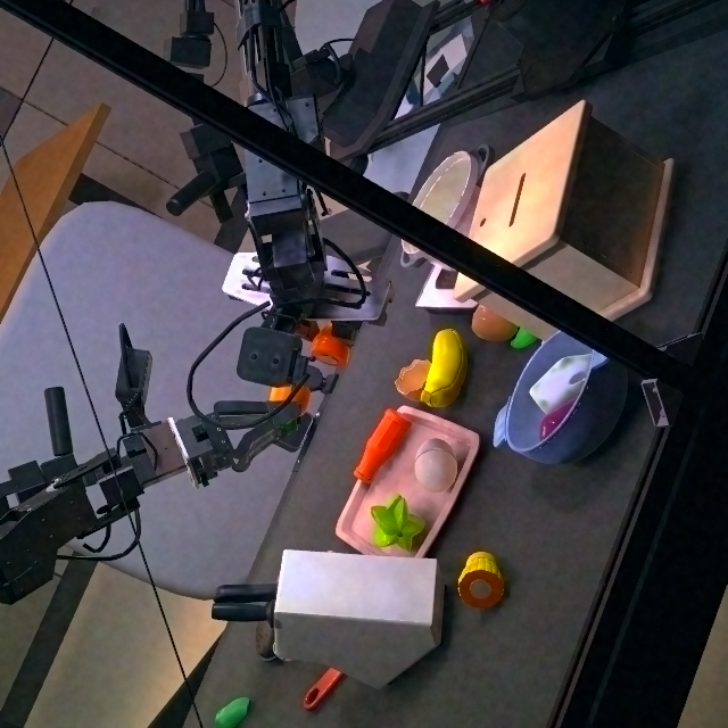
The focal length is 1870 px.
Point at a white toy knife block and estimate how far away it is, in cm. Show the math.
Position in the image: (361, 628)
Edge pixels: (274, 616), (441, 626)
Size in the image = sqrt((441 - 274)^2 + (626 - 616)^2) = 167 px
Actual size ≈ 14.3 cm
Depth = focal length * actual size / size in the image = 1870 * 14.3 / 167 = 160.1 cm
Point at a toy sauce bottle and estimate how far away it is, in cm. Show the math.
Position in the image: (378, 446)
Edge pixels: (360, 479), (401, 414)
Size in the image = sqrt((401 - 360)^2 + (479 - 414)^2) = 77 px
Actual size ≈ 7.8 cm
Depth = focal length * actual size / size in the image = 1870 * 7.8 / 77 = 189.4 cm
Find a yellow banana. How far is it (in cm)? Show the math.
Position in the image: (441, 383)
Edge pixels: (431, 365), (466, 373)
Size in the image = sqrt((466 - 431)^2 + (373 - 365)^2) = 36 px
Actual size ≈ 3.5 cm
Depth = focal length * actual size / size in the image = 1870 * 3.5 / 36 = 181.8 cm
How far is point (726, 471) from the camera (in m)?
1.458
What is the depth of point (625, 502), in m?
1.457
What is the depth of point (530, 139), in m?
1.664
